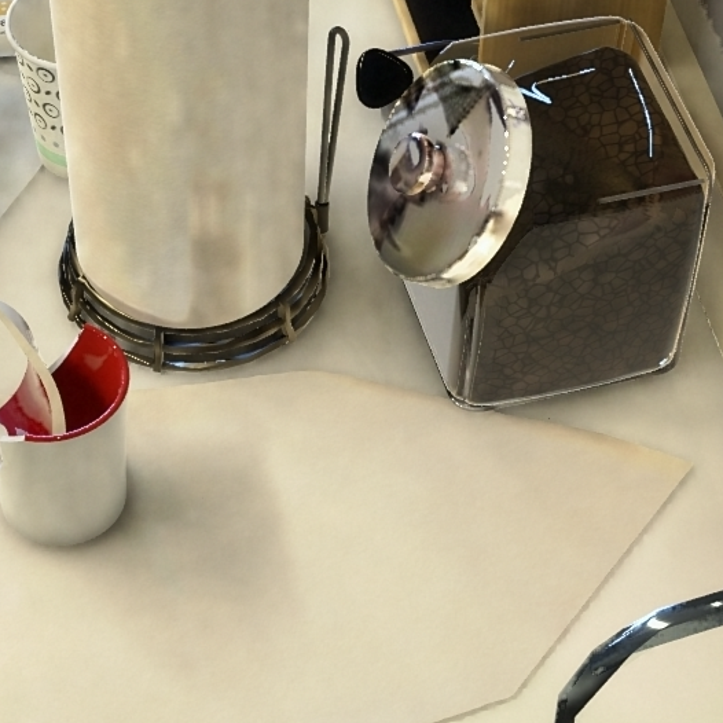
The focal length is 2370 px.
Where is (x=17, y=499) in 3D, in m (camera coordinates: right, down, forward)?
(-0.192, 0.077, 1.319)

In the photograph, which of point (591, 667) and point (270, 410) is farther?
point (270, 410)

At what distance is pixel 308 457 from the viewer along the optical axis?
1.39m

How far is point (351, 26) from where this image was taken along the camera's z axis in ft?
5.37

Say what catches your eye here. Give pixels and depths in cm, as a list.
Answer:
- white mat [382,514]: 136.7 cm
- paper towel roll [227,88]: 127.5 cm
- paper towel holder [318,213]: 148.7 cm
- clear container [604,190]: 130.4 cm

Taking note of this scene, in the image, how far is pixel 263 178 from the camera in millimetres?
1341

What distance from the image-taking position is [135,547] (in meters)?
1.35

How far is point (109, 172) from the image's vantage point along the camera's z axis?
1.33 m

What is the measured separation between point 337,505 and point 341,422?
0.06 meters

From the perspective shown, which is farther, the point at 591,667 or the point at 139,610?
the point at 139,610

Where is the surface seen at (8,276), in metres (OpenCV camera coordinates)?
(-0.220, -0.053, 1.482)

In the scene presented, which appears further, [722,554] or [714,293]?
[714,293]

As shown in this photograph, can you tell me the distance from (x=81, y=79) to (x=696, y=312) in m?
0.42

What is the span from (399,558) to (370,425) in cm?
9.8

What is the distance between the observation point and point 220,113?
1.29 meters

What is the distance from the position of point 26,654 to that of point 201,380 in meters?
0.22

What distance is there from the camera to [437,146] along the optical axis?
1344 millimetres

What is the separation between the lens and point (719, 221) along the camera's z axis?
4.641 ft
